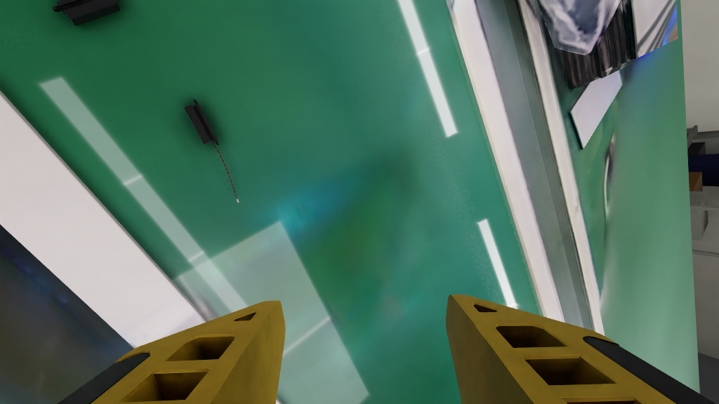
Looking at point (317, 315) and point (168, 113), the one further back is point (317, 315).
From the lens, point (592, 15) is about 0.36 m away.
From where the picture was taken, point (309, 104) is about 0.24 m away.
